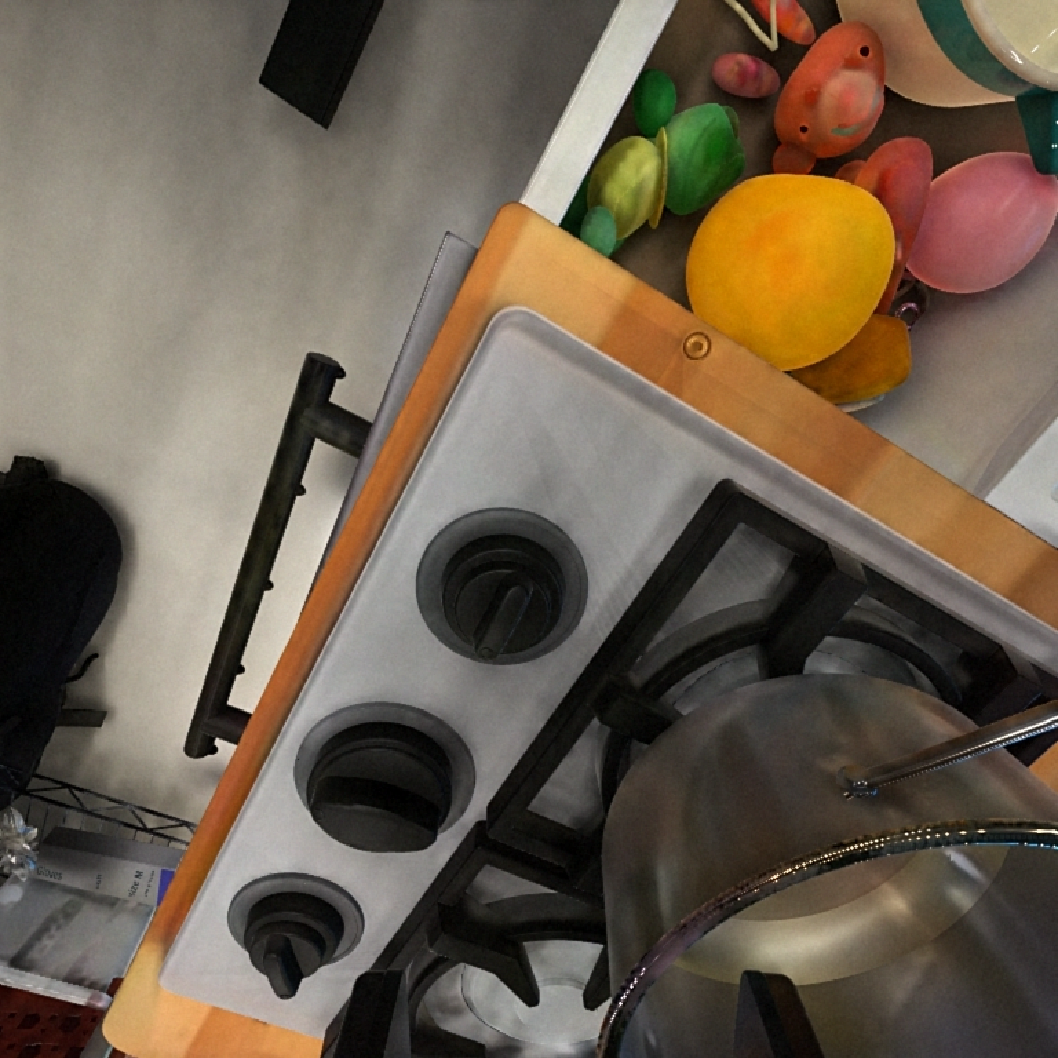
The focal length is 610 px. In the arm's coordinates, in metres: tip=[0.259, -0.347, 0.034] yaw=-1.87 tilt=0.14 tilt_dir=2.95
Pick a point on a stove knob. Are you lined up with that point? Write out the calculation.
Stove knob: pixel (520, 579)
Spot straight below the gripper: (545, 654)
Error right in the picture ~ -0.008 m
Error up in the picture ~ 0.032 m
Picture right, in the arm's axes = (cos(yaw), sin(yaw)) = (cos(-1.87), sin(-1.87)) = (-0.295, -0.956)
Picture up, in the arm's axes = (-sin(yaw), cos(yaw)) = (0.956, -0.295)
Move = error right * picture right + error up * picture up = -0.008 * (-0.295, -0.956) + 0.032 * (0.956, -0.295) = (0.033, -0.002) m
Goal = tip + move = (0.259, -0.347) + (0.033, -0.002) = (0.292, -0.349) m
Distance to move = sqrt(0.033**2 + (-0.002)**2) = 0.033 m
Lined up (within 0.02 m)? 0.033 >= 0.02, so no
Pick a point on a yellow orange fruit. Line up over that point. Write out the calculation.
Yellow orange fruit: pixel (751, 285)
Spot straight below the gripper: (545, 654)
Error right in the picture ~ 0.063 m
Error up in the picture ~ 0.102 m
Picture right, in the arm's axes = (cos(yaw), sin(yaw)) = (cos(-1.87), sin(-1.87)) = (-0.295, -0.956)
Picture up, in the arm's axes = (-sin(yaw), cos(yaw)) = (0.956, -0.295)
Move = error right * picture right + error up * picture up = 0.063 * (-0.295, -0.956) + 0.102 * (0.956, -0.295) = (0.079, -0.090) m
Goal = tip + move = (0.259, -0.347) + (0.079, -0.090) = (0.338, -0.437) m
Distance to move = sqrt(0.079**2 + (-0.090)**2) = 0.120 m
Lined up before the move (within 0.02 m)? 0.120 >= 0.02, so no
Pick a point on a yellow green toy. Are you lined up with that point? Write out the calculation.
Yellow green toy: pixel (615, 201)
Spot straight below the gripper: (545, 654)
Error right in the picture ~ 0.023 m
Error up in the picture ~ 0.126 m
Picture right, in the arm's axes = (cos(yaw), sin(yaw)) = (cos(-1.87), sin(-1.87)) = (-0.295, -0.956)
Picture up, in the arm's axes = (-sin(yaw), cos(yaw)) = (0.956, -0.295)
Move = error right * picture right + error up * picture up = 0.023 * (-0.295, -0.956) + 0.126 * (0.956, -0.295) = (0.114, -0.059) m
Goal = tip + move = (0.259, -0.347) + (0.114, -0.059) = (0.373, -0.406) m
Distance to move = sqrt(0.114**2 + (-0.059)**2) = 0.128 m
Lined up (within 0.02 m)? 0.128 >= 0.02, so no
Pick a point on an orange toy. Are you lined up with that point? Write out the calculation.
Orange toy: pixel (832, 110)
Spot straight below the gripper: (545, 654)
Error right in the picture ~ 0.091 m
Error up in the picture ~ 0.153 m
Picture right, in the arm's axes = (cos(yaw), sin(yaw)) = (cos(-1.87), sin(-1.87)) = (-0.295, -0.956)
Picture up, in the arm's axes = (-sin(yaw), cos(yaw)) = (0.956, -0.295)
Move = error right * picture right + error up * picture up = 0.091 * (-0.295, -0.956) + 0.153 * (0.956, -0.295) = (0.119, -0.132) m
Goal = tip + move = (0.259, -0.347) + (0.119, -0.132) = (0.378, -0.479) m
Distance to move = sqrt(0.119**2 + (-0.132)**2) = 0.178 m
Lined up (within 0.02 m)? 0.178 >= 0.02, so no
